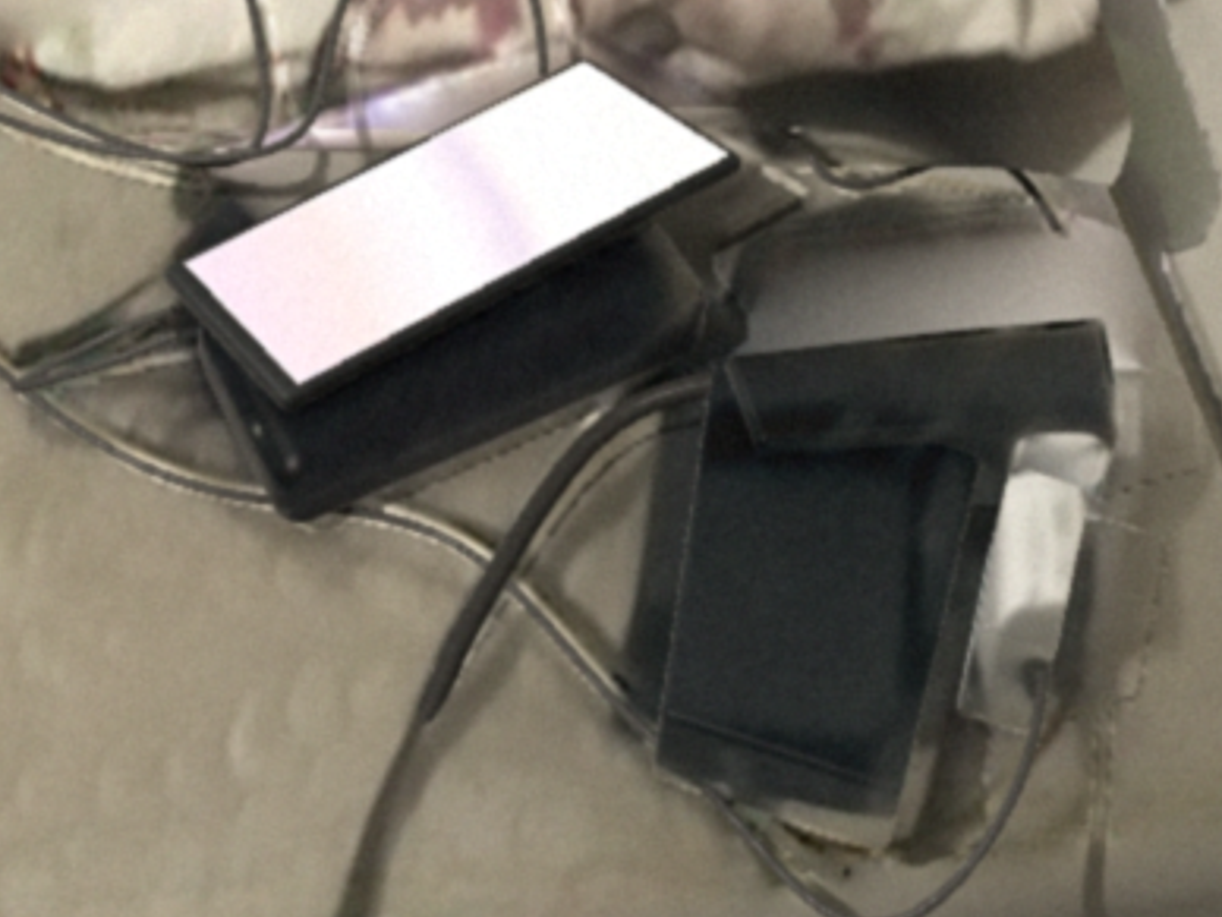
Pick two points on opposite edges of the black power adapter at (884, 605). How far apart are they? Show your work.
Actual size ≈ 14.8 cm
Endpoints: (849, 840), (926, 334)
Size in the image = √((926 - 849)² + (840 - 334)²) = 512 px
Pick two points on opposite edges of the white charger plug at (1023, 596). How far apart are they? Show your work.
Actual size ≈ 7.0 cm
Endpoints: (996, 724), (1049, 475)
Size in the image = √((1049 - 996)² + (724 - 475)²) = 255 px
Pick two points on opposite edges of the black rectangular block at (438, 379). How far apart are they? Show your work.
Actual size ≈ 14.4 cm
Endpoints: (233, 429), (705, 316)
Size in the image = √((705 - 233)² + (429 - 316)²) = 485 px
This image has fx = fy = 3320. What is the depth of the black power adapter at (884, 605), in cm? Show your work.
Distance = focal length · actual size / size in the image = 3320 · 14.8 / 512 = 96.0 cm
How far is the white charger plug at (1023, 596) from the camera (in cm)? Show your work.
Distance = focal length · actual size / size in the image = 3320 · 7.0 / 255 = 91.1 cm
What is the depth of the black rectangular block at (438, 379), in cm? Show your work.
Distance = focal length · actual size / size in the image = 3320 · 14.4 / 485 = 98.6 cm
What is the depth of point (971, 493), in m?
0.929
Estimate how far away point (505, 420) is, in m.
0.970
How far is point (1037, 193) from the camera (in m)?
1.032
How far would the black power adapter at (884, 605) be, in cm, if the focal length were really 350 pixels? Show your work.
Distance = focal length · actual size / size in the image = 350 · 14.8 / 512 = 10.1 cm
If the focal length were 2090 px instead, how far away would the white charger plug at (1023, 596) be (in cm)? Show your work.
Distance = focal length · actual size / size in the image = 2090 · 7.0 / 255 = 57.4 cm
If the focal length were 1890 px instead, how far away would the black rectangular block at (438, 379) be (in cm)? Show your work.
Distance = focal length · actual size / size in the image = 1890 · 14.4 / 485 = 56.1 cm
